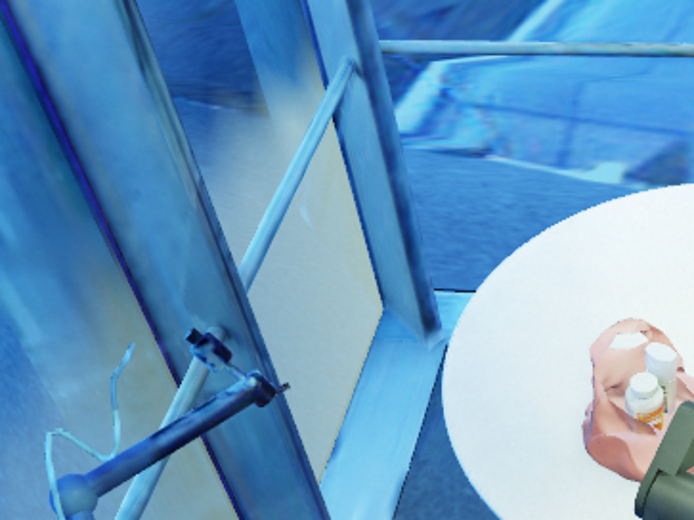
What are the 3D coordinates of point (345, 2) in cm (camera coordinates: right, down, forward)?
(0.4, -55.3, 280.1)

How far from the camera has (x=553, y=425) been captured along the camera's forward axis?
5.903 ft

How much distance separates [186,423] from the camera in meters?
1.43

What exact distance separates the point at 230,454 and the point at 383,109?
0.91 metres

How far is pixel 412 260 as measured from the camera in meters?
3.29

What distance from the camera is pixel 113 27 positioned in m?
1.93

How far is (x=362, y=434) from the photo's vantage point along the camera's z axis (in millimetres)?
3296

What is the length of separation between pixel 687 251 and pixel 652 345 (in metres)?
0.37

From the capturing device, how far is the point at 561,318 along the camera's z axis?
1972 millimetres

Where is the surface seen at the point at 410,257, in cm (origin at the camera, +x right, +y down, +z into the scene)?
(16.6, -0.7, 327.4)

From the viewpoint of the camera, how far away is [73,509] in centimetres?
139.4

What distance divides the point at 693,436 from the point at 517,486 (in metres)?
0.60

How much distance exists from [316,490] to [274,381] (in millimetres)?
347

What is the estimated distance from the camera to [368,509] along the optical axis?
10.181 ft

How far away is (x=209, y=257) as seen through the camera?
2210mm

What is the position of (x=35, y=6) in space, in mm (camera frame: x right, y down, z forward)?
(-438, -360, 1947)
